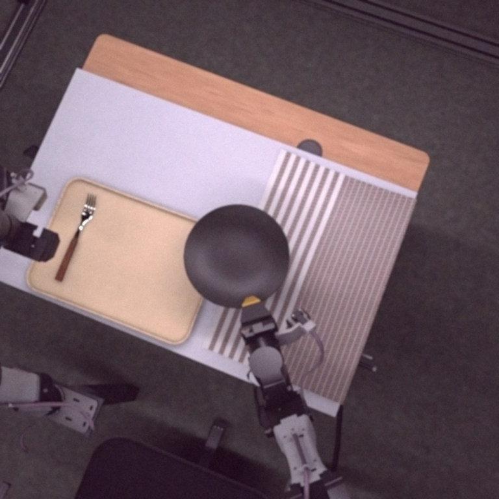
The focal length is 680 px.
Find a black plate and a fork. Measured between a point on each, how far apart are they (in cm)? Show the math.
Black plate: at (225, 259), depth ≈ 135.2 cm
Fork: at (62, 269), depth ≈ 145.3 cm
Offset across the image ≈ 35.3 cm
Depth offset = 145.3 − 135.2 = 10.1 cm
Straight-line distance = √(offset across the image² + depth offset²) = √(35.3² + 10.1²) = 36.7 cm
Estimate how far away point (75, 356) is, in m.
2.146
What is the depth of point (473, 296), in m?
2.098
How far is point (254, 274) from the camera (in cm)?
134.3
